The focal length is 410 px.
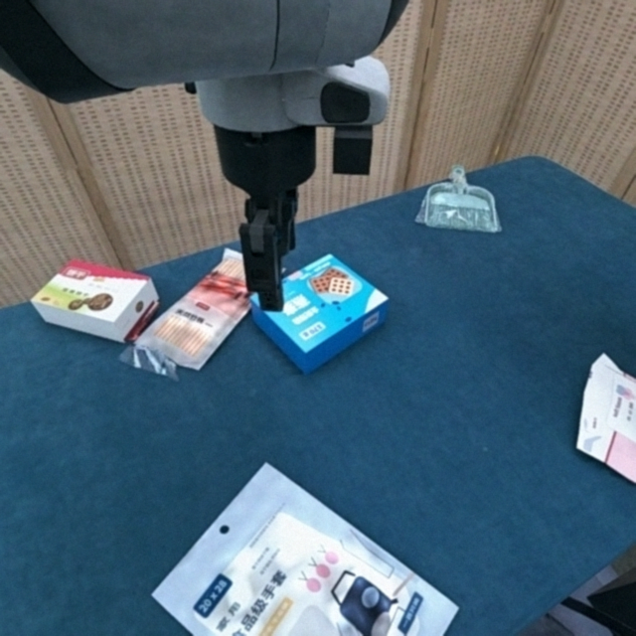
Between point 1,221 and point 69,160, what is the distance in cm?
29.9

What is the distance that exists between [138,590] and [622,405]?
615 mm

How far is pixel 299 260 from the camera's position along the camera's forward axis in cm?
77.0

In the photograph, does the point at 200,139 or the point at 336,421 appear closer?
the point at 336,421

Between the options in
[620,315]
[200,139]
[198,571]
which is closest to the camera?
[198,571]

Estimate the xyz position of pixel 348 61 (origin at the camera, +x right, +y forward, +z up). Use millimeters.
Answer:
(14, 185, 115)

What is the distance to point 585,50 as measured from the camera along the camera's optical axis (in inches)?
45.85

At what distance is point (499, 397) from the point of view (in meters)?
0.58

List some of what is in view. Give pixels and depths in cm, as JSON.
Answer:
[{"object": "blue cookie box", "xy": [323, 330], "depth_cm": 58.7}]

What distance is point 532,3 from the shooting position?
3.892 feet

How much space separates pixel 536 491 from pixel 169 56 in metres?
0.56

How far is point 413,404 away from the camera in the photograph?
57.1 cm

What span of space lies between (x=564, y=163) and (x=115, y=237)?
4.742 ft

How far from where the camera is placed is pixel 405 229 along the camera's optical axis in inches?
32.95

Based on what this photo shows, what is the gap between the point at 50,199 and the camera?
44.94 inches

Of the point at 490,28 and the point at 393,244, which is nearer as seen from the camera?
the point at 393,244

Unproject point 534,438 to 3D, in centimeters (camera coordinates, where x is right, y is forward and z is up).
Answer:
(28.3, 53.9, -15.8)

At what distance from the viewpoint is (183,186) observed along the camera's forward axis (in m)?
1.23
